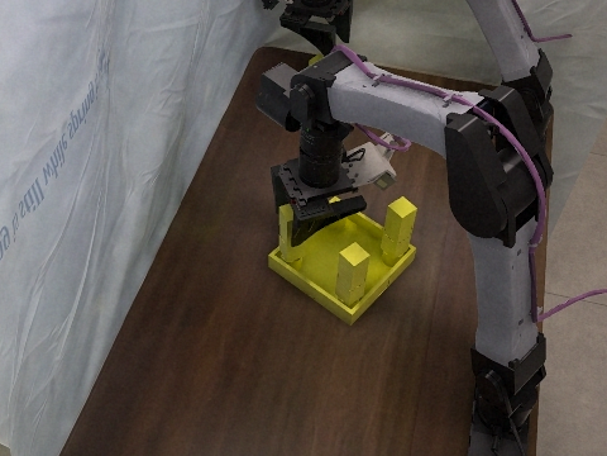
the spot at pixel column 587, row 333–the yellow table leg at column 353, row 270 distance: 1197 millimetres
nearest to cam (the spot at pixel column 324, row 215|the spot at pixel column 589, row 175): The spot at pixel column 324, row 215
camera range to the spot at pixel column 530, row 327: 855 millimetres
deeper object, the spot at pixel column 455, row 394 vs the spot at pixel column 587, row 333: The spot at pixel column 587, row 333
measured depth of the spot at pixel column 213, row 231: 1184 millimetres
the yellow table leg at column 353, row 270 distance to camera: 994 millimetres
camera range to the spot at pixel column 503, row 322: 832 millimetres
